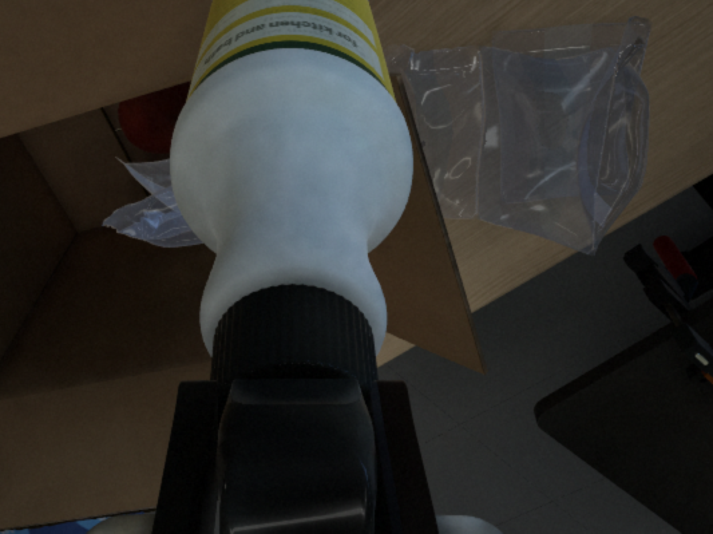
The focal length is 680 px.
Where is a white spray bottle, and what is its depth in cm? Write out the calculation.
Position in the image: (294, 86)
Endpoints: (171, 177), (412, 177)
Apparent size = 412 − 171 = 241 px
Actual size ≈ 6.5 cm
Depth = focal length × actual size ÷ apparent size = 680 × 6.5 ÷ 241 = 18.3 cm
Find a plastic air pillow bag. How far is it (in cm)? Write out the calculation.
Position in the image: (543, 95)
Endpoints: (516, 29), (540, 236)
Apparent size = √((540 − 516)² + (236 − 29)²) = 208 px
Actual size ≈ 18.5 cm
Depth = focal length × actual size ÷ apparent size = 680 × 18.5 ÷ 208 = 60.5 cm
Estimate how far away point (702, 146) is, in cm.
67.4
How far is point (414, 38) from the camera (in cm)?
62.7
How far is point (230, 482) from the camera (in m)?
0.09
